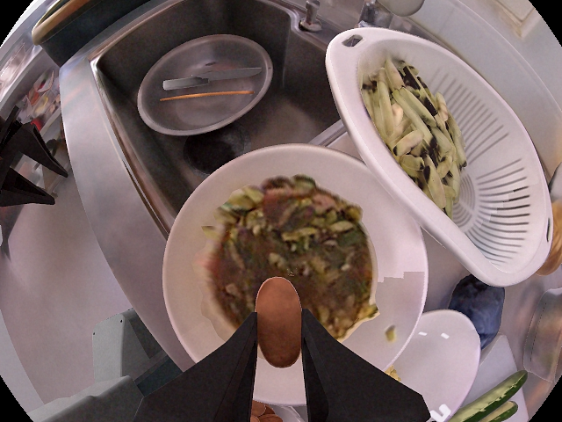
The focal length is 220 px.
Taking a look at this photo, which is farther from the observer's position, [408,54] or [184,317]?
[408,54]

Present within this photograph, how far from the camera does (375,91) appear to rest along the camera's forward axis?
0.571ft

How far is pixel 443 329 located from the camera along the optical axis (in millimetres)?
174

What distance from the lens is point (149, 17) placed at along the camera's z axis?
343mm

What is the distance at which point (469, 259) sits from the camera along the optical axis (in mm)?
115

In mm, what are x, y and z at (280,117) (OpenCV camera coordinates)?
(-1, -211, 476)

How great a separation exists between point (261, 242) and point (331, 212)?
0.213 feet

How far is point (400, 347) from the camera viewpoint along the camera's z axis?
0.12 meters

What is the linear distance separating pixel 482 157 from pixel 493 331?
0.23 meters

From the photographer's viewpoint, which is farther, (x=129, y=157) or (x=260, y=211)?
(x=129, y=157)

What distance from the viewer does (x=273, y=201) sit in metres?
0.19

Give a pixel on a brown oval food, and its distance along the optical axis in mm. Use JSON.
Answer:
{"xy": [277, 338], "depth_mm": 101}

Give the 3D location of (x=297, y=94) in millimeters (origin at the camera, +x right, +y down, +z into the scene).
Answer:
(35, -251, 439)

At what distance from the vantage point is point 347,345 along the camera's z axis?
155 mm

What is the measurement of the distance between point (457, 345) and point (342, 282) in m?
0.18

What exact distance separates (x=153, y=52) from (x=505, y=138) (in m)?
0.76

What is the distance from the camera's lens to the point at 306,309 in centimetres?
10.0

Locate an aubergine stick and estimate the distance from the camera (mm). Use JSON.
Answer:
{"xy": [407, 98], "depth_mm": 153}

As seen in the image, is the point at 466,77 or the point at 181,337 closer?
the point at 181,337
